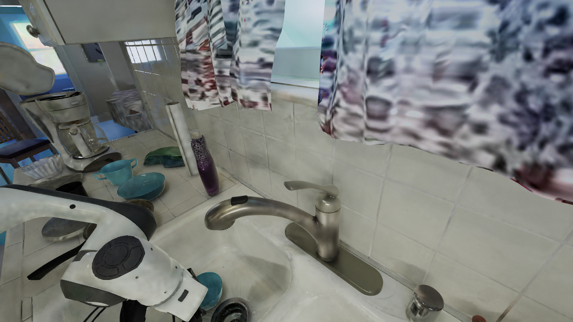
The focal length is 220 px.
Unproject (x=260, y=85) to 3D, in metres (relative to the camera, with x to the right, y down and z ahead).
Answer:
(-0.052, -0.155, 0.454)

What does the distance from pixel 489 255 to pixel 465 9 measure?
34.1cm

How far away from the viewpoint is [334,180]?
501 millimetres

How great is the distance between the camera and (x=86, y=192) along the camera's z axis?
78.1cm

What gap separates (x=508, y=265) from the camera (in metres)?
0.325

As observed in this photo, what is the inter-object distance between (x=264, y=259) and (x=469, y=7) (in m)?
0.679

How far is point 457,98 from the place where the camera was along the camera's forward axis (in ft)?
0.860

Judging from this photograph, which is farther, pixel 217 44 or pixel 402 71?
pixel 217 44

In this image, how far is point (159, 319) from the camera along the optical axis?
621mm

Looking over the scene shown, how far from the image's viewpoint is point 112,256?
1.147ft

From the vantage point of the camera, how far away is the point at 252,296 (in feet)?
2.175

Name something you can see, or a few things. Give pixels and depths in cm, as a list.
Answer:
- glass coffee pot (83, 133): 91.7 cm
- purple dish soap bottle (203, 165): 69.3 cm
- faucet (324, 225): 45.8 cm
- white roll (184, 132): 80.2 cm
- cabinet door (42, 18): 49.1 cm

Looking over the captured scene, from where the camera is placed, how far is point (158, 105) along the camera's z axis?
1176 mm

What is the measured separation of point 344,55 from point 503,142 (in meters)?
0.210

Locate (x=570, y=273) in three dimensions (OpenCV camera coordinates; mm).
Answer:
(356, 140, 279)

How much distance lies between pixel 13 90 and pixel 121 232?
3.287 feet

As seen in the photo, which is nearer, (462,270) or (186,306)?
(462,270)

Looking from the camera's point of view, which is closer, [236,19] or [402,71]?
[402,71]
